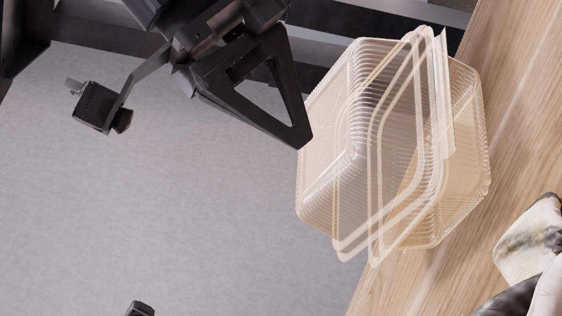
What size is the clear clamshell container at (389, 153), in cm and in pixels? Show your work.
Physical span ~ 13.8 cm
Opposite edges: (376, 37), (399, 250)
Span in pixels = sqrt((399 - 376)**2 + (250 - 37)**2) = 214 px
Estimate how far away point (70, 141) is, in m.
2.302
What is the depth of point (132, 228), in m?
2.033
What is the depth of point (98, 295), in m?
1.805
